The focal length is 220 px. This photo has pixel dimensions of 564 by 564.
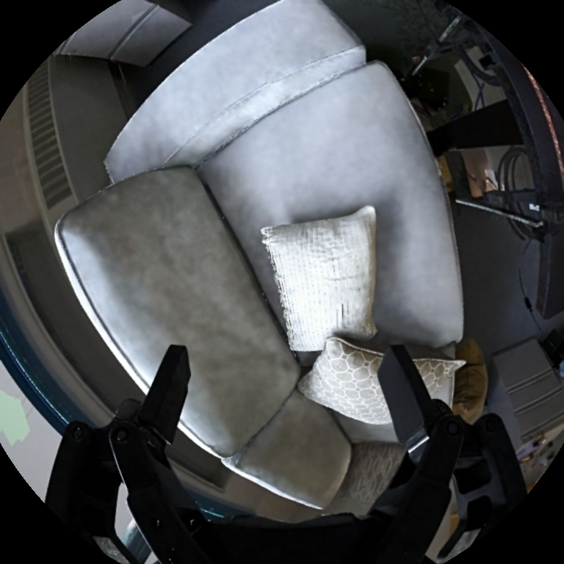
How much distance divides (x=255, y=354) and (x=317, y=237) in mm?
407

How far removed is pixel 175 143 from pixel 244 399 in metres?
0.772

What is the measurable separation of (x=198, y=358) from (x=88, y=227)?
1.459 feet

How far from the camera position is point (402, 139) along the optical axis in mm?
385

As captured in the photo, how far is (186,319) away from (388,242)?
55.0 centimetres

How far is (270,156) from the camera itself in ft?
1.687

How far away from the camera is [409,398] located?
0.063 m

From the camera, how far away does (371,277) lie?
0.479 metres

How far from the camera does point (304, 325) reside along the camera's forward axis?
56.5 cm

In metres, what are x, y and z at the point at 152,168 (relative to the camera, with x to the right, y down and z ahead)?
(-0.381, -0.333, 0.522)

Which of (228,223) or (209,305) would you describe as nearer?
(209,305)

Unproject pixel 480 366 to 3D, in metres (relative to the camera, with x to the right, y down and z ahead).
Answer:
(1.107, 0.468, 0.834)

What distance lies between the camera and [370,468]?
0.892 m

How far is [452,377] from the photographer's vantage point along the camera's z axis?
646 millimetres

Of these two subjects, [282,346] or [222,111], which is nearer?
[222,111]

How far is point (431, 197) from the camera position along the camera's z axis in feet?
1.430

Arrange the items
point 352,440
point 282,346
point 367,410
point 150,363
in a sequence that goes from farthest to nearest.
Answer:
point 352,440 > point 282,346 > point 367,410 > point 150,363
